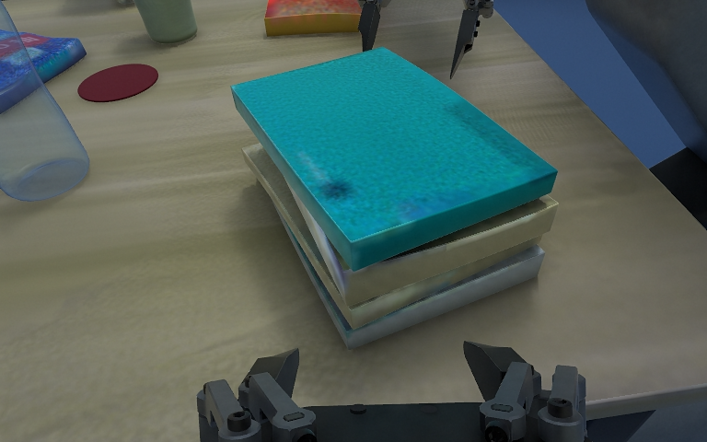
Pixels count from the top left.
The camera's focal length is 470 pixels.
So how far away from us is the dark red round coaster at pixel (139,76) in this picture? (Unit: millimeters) 559
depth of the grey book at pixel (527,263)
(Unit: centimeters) 29.9
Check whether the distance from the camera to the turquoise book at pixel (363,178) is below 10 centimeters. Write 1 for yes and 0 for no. 0
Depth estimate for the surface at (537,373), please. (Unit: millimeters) 156
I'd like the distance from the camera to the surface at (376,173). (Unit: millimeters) 260
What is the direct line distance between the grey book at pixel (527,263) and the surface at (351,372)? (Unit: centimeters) 13.2
